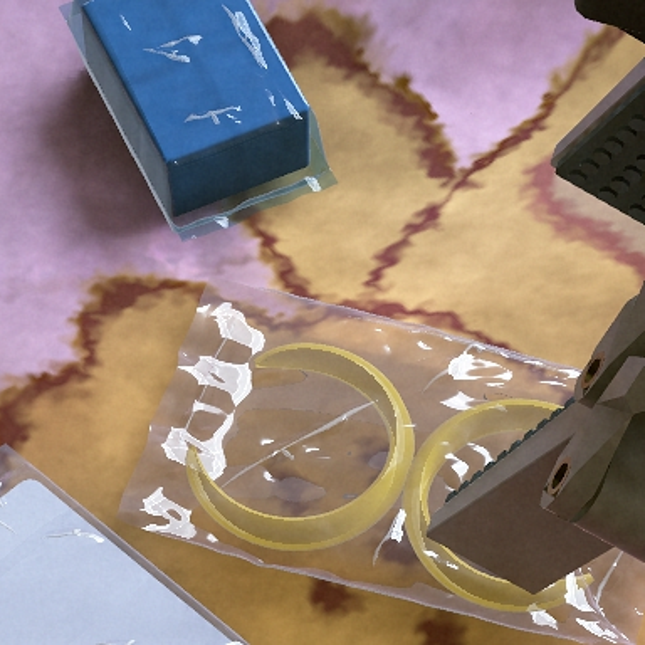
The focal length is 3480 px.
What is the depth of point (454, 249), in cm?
63.4
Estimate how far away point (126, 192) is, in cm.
64.4
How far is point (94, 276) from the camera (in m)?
0.634
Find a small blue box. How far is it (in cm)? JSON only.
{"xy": [207, 126], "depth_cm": 62.6}
